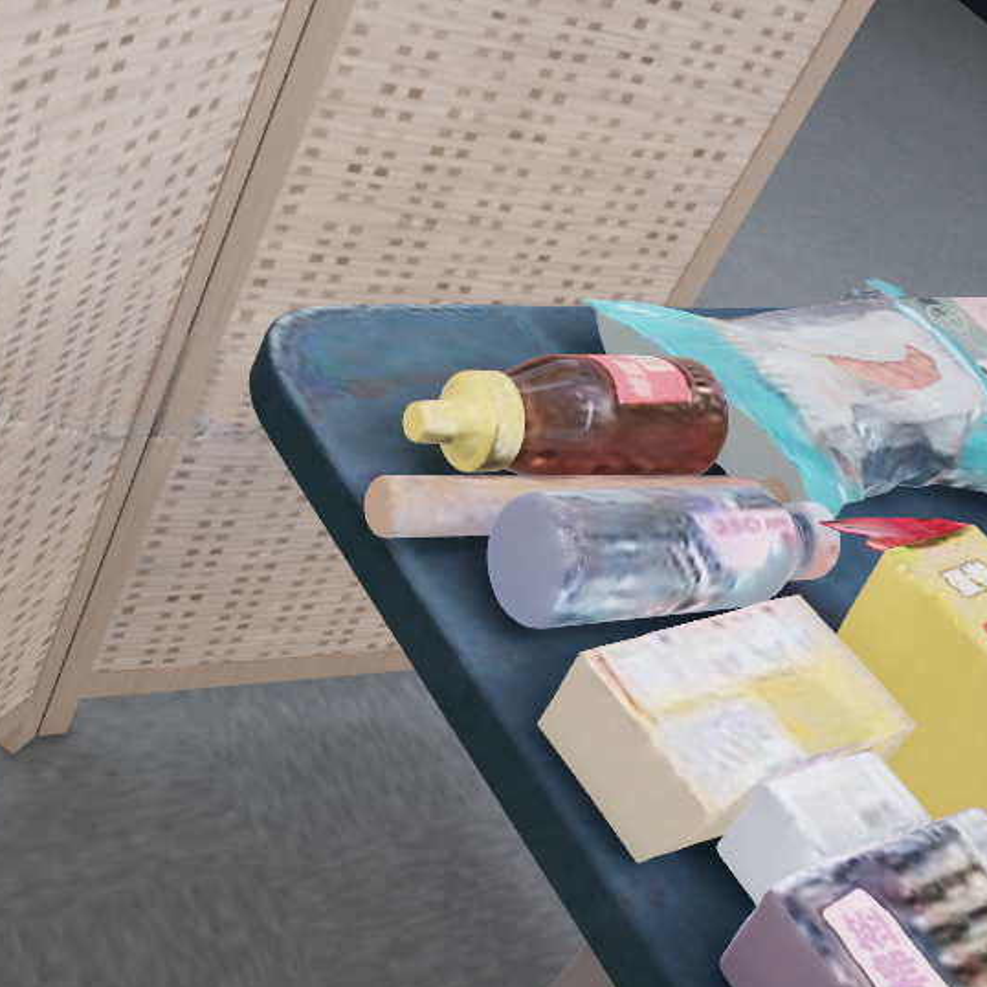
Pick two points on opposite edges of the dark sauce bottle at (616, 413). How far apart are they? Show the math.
Actual span ≈ 5.2 cm
Edge pixels: (616, 356), (616, 474)
Span in the image = 474 - 356 = 118 px
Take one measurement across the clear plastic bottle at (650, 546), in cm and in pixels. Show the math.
Actual span ≈ 5.1 cm
Edge pixels: (645, 488), (656, 616)
Span in the image = √((656 - 645)² + (616 - 488)²) = 128 px
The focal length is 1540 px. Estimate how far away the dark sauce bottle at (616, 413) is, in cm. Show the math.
Distance = focal length · actual span / span in the image = 1540 · 5.2 / 118 = 67.9 cm
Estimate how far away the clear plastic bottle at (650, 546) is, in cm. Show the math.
Distance = focal length · actual span / span in the image = 1540 · 5.1 / 128 = 61.4 cm
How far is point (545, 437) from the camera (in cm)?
64.3
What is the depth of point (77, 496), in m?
1.197
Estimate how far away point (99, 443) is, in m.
1.172
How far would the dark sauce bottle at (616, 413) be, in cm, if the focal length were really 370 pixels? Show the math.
Distance = focal length · actual span / span in the image = 370 · 5.2 / 118 = 16.3 cm
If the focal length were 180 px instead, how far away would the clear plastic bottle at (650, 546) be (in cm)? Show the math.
Distance = focal length · actual span / span in the image = 180 · 5.1 / 128 = 7.2 cm
